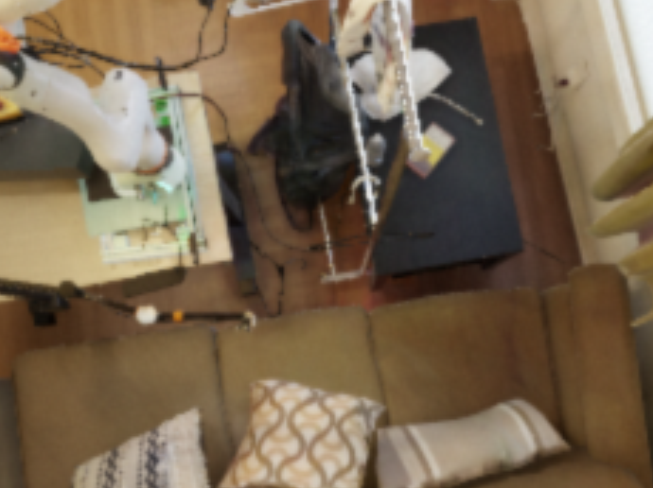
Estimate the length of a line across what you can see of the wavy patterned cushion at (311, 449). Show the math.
Physical size ~ 39.0 cm
Edges: (247, 435), (365, 462)
Size in the image = sqrt((365 - 247)**2 + (462 - 435)**2) = 121 px
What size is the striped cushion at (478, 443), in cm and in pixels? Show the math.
Physical size ~ 59.3 cm
Edges: (375, 467), (553, 427)
Size in the image = sqrt((553 - 375)**2 + (467 - 427)**2) = 182 px
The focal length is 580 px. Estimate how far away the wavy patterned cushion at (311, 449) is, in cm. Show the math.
Depth = focal length * physical size / size in the image = 580 * 39.0 / 121 = 186.9 cm
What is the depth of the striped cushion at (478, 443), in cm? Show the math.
Depth = focal length * physical size / size in the image = 580 * 59.3 / 182 = 189.0 cm
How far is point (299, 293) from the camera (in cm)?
254.0
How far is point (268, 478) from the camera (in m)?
1.786
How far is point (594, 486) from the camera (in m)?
1.745
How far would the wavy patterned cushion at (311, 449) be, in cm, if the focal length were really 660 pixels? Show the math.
Depth = focal length * physical size / size in the image = 660 * 39.0 / 121 = 212.7 cm
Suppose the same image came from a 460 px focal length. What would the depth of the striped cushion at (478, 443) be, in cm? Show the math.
Depth = focal length * physical size / size in the image = 460 * 59.3 / 182 = 149.9 cm
